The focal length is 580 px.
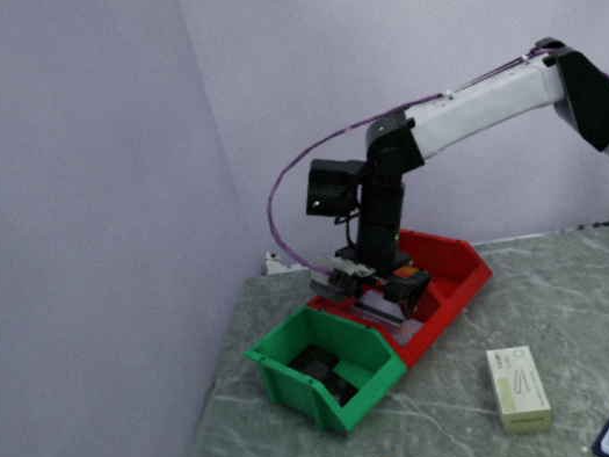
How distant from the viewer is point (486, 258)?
1016 mm

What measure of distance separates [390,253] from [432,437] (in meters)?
0.239

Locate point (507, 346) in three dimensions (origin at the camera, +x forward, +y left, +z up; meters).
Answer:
(0.807, -0.291, -0.169)

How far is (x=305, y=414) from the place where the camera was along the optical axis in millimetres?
785

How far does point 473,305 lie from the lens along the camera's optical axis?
2.972 feet

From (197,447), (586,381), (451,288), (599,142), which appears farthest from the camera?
(451,288)

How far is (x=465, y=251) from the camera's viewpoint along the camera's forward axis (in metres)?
0.923

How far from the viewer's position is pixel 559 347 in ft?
2.559

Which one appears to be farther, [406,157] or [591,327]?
[591,327]

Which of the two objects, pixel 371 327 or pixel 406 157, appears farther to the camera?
pixel 371 327

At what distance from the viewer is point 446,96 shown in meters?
0.701

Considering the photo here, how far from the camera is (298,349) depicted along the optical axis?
34.26 inches

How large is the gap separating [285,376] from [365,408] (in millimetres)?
110

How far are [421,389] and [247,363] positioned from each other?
0.284 metres

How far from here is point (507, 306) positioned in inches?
34.79

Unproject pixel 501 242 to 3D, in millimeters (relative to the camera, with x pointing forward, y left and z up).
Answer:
(1048, -366, -27)

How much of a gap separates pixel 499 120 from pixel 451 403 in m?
0.366
